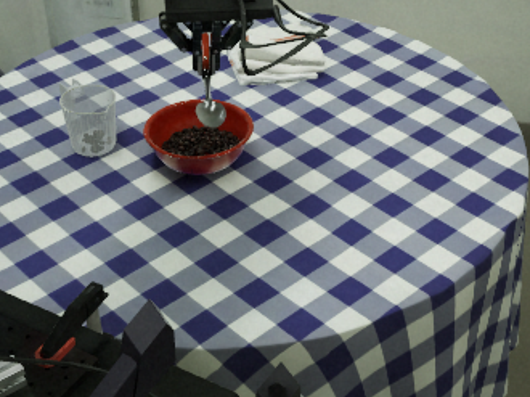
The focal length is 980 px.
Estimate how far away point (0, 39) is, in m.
2.753
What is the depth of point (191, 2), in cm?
120.9
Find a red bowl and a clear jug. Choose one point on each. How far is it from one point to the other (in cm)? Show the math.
Red bowl: at (159, 132), depth: about 150.9 cm
Clear jug: at (82, 119), depth: about 145.7 cm
Difference across the image: about 10.7 cm
Depth difference = 150.9 - 145.7 = 5.2 cm
Distance = sqrt(difference across the image^2 + depth difference^2) = sqrt(10.7^2 + 5.2^2) = 11.9 cm
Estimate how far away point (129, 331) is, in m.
0.835
